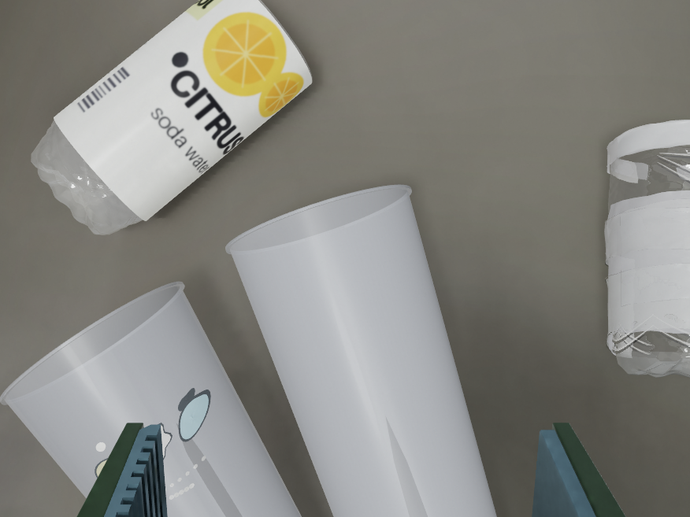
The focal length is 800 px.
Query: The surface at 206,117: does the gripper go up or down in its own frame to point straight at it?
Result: up
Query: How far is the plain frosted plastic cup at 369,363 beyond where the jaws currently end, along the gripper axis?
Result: 11.4 cm
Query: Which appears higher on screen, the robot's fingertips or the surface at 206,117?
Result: the surface at 206,117
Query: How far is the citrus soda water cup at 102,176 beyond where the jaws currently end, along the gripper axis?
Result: 17.2 cm
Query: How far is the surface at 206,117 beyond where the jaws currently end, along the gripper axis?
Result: 18.7 cm
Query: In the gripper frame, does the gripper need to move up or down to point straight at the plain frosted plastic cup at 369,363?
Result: down
